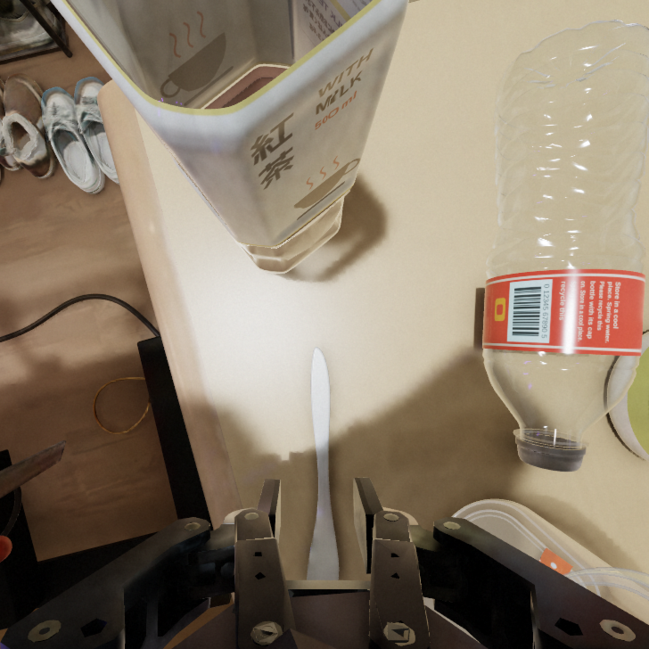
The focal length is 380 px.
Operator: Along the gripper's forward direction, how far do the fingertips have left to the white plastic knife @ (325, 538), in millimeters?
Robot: 49 millimeters.
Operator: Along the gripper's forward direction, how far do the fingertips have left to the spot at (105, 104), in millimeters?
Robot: 59 millimeters.
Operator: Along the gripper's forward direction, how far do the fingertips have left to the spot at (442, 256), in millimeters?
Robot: 53 millimeters.
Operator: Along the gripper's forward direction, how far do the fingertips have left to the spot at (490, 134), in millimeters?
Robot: 53 millimeters.
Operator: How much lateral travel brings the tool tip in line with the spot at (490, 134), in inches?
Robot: About 4.1 inches right.
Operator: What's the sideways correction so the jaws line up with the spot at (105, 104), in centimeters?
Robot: Something like 12.6 centimeters left.
